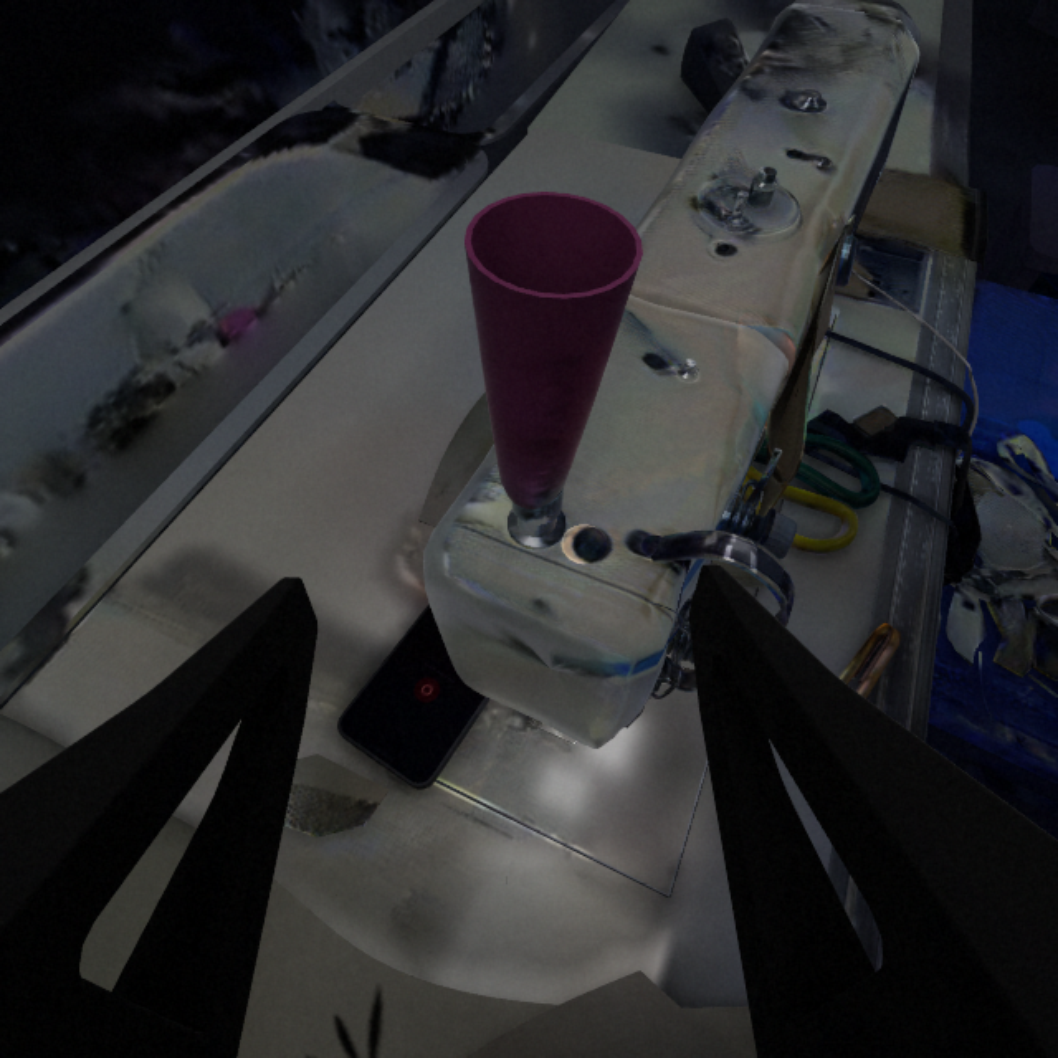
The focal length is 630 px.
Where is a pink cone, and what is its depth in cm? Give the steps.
Pixel: (541, 382)
Edge pixels: (492, 433), (570, 193)
Size in pixels = √((570 − 492)² + (433 − 193)²) = 252 px
True size ≈ 5.9 cm
Depth = focal length × true size ÷ size in pixels = 630 × 5.9 ÷ 252 = 14.8 cm
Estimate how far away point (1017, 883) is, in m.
0.05
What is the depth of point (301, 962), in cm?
33.9
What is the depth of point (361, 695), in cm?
41.2
